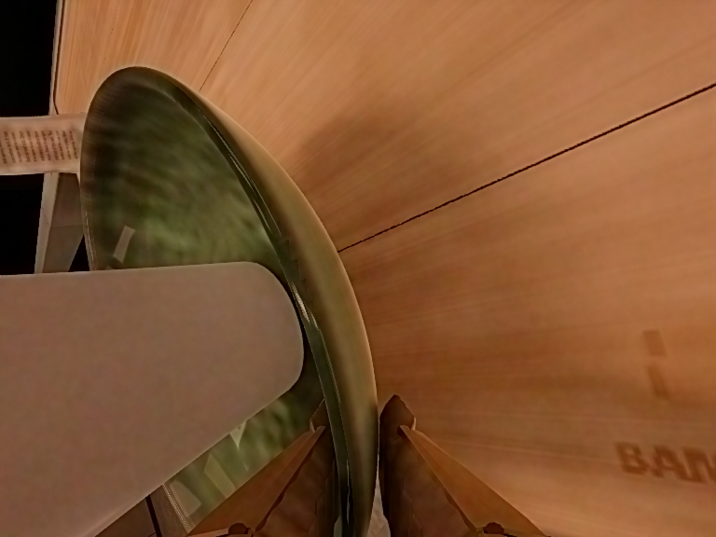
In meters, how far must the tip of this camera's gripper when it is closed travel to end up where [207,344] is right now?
0.057

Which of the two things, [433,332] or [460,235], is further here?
[433,332]

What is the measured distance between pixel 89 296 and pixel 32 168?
35.0 cm

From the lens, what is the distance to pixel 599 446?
0.444 ft

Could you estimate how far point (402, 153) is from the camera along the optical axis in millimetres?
169

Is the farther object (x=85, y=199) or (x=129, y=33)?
(x=129, y=33)

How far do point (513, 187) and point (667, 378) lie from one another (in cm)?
7.8

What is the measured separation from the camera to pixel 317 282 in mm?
79

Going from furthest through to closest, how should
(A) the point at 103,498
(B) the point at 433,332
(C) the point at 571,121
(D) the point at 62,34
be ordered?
(D) the point at 62,34 > (B) the point at 433,332 > (C) the point at 571,121 > (A) the point at 103,498

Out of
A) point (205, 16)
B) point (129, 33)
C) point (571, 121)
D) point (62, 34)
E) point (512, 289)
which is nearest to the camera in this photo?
point (571, 121)

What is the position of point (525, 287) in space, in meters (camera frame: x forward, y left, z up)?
(0.143, -0.063, -0.007)

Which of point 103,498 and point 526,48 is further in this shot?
point 526,48

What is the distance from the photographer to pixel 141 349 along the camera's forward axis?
0.354 feet

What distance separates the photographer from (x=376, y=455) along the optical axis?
9.5cm

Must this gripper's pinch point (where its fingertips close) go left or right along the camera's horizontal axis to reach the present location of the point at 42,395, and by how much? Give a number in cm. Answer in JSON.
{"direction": "left", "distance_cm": 7.6}

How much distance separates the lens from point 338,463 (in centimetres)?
7.8

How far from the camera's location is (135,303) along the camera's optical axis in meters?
0.115

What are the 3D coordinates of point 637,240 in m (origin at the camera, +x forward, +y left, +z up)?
(0.115, -0.086, 0.009)

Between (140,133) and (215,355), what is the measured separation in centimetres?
9.8

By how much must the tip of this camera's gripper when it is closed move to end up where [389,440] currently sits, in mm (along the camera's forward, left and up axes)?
(-19, -7, 7)

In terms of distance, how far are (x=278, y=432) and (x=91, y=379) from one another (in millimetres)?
106

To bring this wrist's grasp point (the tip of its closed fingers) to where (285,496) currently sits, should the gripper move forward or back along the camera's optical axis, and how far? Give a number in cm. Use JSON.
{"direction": "back", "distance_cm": 3.7}

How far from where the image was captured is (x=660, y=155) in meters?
0.107

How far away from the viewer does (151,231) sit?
0.201 meters

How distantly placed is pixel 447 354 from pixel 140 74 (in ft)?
0.510

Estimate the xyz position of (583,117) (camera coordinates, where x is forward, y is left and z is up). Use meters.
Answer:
(0.119, -0.071, 0.048)
